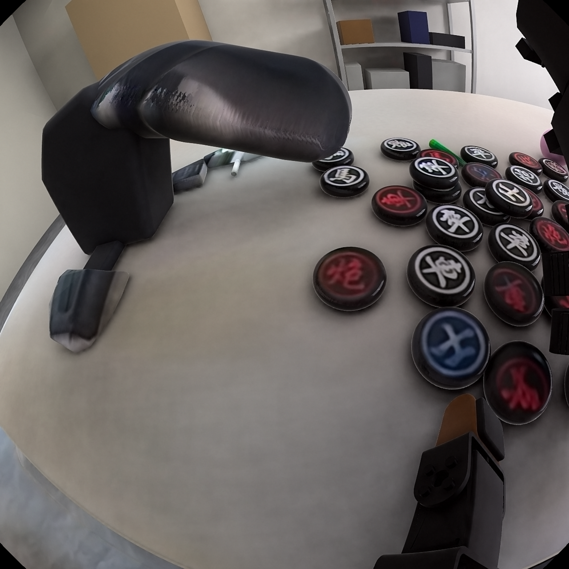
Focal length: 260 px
Prompt: Estimate the distance from the camera to point column 473, row 381.
Response: That's 9.8 centimeters.

Prompt: What's the z-distance of point column 559, row 189 from the camera?
Response: 15.0 centimeters from the camera.

Prompt: What's the z-distance of point column 105, row 254 from the camera?
Response: 23.5 centimeters, roughly.

Prompt: Using depth, how far is point column 473, row 381 from point column 105, row 254?
Response: Roughly 32.2 centimeters in a straight line.

Prompt: What is the depth value of point column 458, row 163?
Response: 21.3 centimeters or so.

Prompt: Judging from the image, how far is point column 559, row 189 from point column 529, row 167?
Response: 4.3 centimeters or so.

